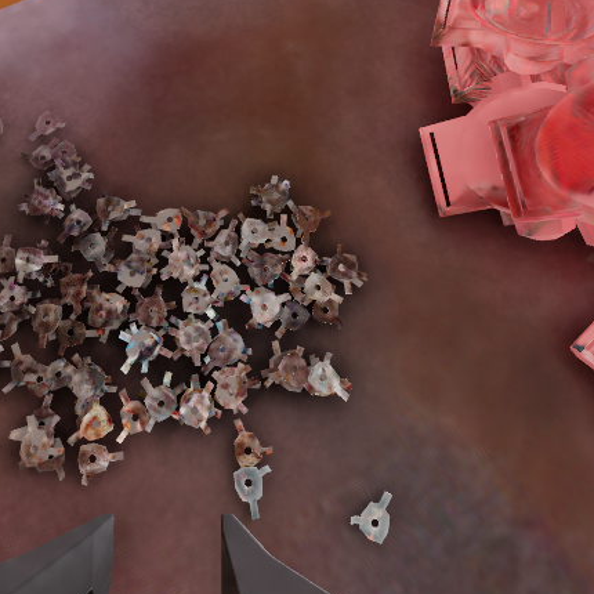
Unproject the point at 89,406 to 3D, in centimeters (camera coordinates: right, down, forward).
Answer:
(-7.1, 3.3, 13.2)

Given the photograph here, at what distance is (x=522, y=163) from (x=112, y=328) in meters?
0.14

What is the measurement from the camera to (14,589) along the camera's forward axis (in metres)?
0.06

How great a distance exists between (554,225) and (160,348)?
0.449 ft

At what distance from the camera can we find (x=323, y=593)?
64 millimetres

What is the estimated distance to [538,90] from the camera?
0.13 metres

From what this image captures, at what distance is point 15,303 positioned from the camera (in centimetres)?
12.4

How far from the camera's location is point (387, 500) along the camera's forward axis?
0.498 ft

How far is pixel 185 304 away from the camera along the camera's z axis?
136mm

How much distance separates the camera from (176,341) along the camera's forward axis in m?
0.14

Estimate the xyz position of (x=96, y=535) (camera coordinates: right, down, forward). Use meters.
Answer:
(-0.043, 0.045, 0.088)

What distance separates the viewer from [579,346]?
160mm

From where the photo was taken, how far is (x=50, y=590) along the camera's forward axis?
6.7 cm

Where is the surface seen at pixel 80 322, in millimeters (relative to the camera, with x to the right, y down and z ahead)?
(-76, 7, 131)
